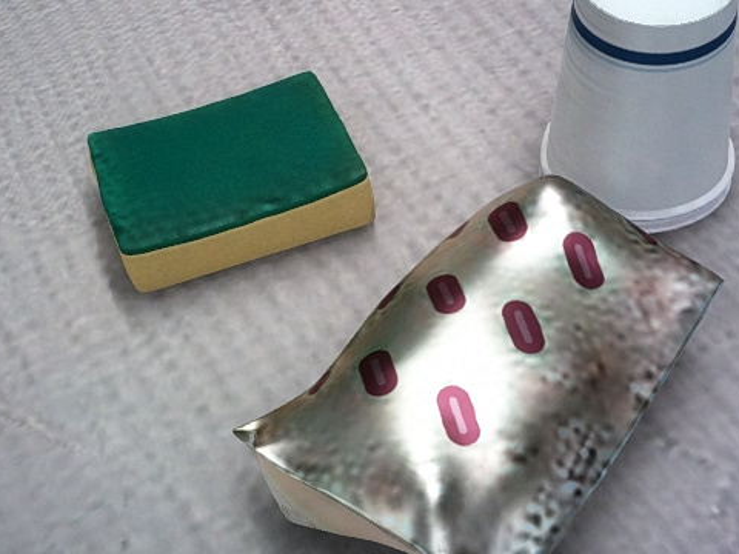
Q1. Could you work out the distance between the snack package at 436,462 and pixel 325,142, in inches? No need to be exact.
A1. 6

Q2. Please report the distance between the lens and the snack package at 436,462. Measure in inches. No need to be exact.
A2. 14

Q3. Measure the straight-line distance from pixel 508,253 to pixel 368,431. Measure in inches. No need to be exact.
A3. 3

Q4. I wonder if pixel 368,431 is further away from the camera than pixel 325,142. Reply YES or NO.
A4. NO

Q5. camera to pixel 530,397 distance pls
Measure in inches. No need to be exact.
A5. 15

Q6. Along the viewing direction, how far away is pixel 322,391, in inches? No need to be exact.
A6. 16

